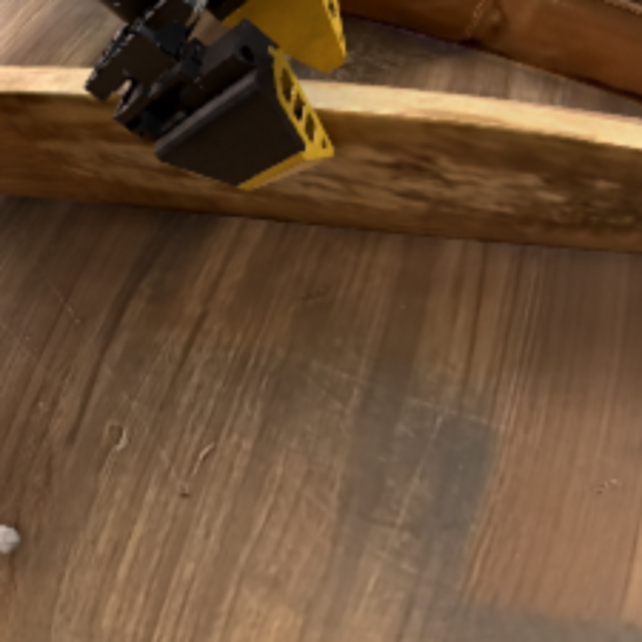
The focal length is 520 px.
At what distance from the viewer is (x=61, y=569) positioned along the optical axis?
23.9 centimetres

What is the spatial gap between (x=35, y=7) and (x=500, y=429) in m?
0.54

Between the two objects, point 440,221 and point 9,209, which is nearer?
point 440,221

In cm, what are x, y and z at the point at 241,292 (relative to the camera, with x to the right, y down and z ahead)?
(-4.5, -1.5, 29.5)

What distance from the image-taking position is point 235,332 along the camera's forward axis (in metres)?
0.29

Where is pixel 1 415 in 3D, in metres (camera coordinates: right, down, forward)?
(-0.185, 0.064, 0.268)

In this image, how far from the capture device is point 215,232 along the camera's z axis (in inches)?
12.15

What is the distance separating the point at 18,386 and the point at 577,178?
328mm

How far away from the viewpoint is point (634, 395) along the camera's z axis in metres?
0.27

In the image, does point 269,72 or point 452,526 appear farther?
point 452,526

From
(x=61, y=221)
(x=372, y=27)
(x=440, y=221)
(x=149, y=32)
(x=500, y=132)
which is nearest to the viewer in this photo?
(x=149, y=32)

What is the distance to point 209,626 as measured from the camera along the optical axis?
9.13 inches

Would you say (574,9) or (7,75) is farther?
(574,9)

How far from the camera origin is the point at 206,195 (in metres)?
0.29

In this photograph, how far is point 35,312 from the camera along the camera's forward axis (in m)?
0.29

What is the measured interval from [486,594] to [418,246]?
7.88 inches

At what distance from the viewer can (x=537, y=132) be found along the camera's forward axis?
0.20m

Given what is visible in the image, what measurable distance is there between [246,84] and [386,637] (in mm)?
250

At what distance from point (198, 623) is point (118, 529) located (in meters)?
0.06

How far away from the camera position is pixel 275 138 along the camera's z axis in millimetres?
172

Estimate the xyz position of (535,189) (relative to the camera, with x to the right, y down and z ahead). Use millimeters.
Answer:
(110, -65, 246)

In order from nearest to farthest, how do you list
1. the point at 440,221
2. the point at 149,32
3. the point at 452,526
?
the point at 149,32
the point at 452,526
the point at 440,221

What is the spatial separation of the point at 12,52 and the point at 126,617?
443 mm
